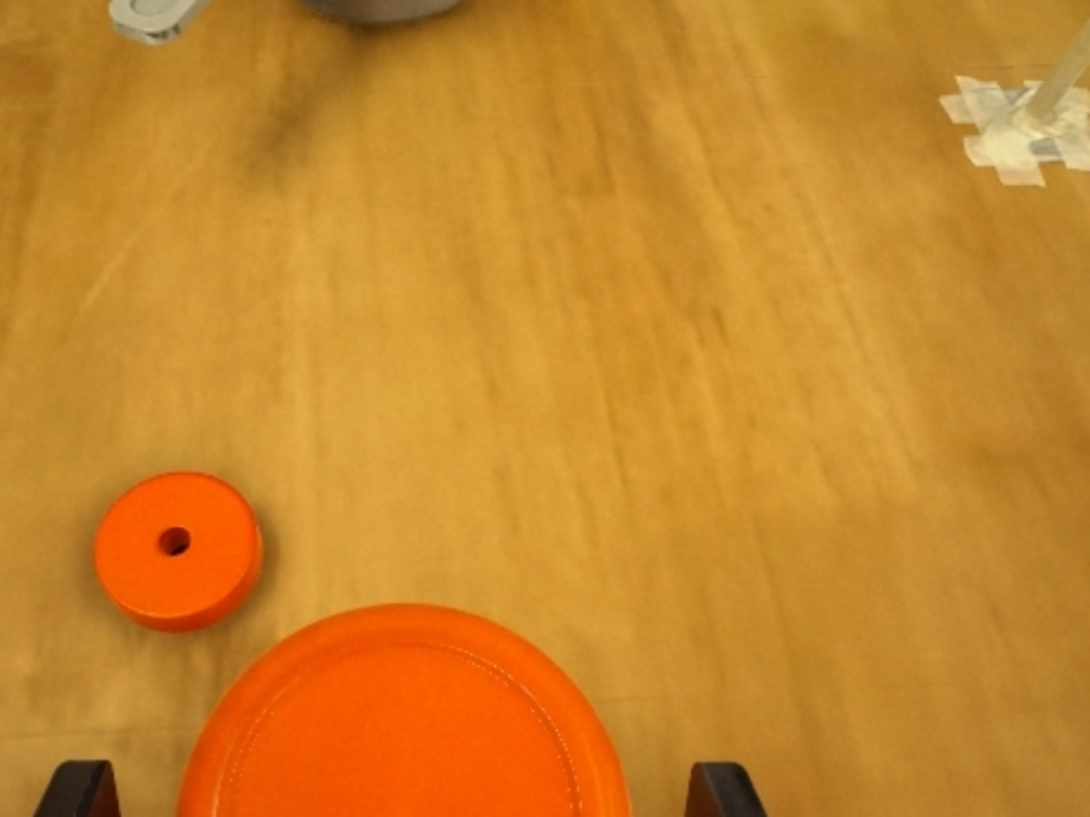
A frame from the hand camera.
From the image, the width of the orange disc at <146, 509> is estimated at 3.6 cm.
As for the white peg at <1046, 110> and the orange disc at <146, 509>, the farther away is the white peg.
